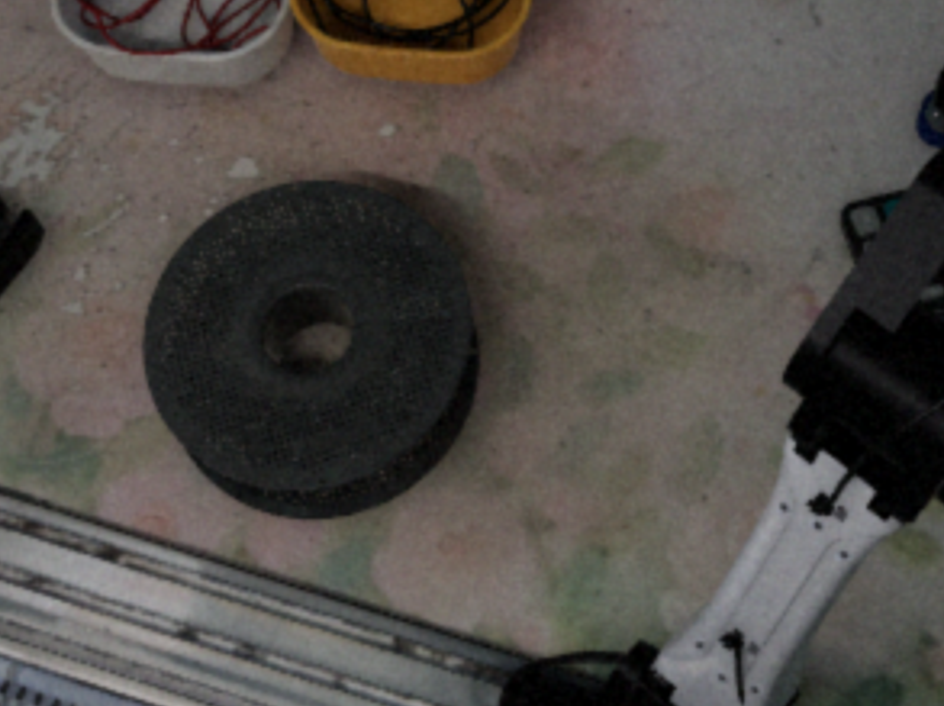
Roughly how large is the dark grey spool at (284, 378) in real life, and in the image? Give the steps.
Real size ≈ 20.0 cm
Edges: (197, 466), (434, 229)
Size in pixels = √((434 - 197)² + (466 - 229)²) = 335 px
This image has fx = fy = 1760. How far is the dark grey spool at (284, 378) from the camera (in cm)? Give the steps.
Distance = focal length × real size / size in pixels = 1760 × 20.0 / 335 = 105.1 cm
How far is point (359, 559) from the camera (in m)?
1.07
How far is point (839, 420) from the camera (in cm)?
74.7
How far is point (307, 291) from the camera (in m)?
1.09
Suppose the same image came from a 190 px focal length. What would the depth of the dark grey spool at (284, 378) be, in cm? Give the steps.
Distance = focal length × real size / size in pixels = 190 × 20.0 / 335 = 11.3 cm
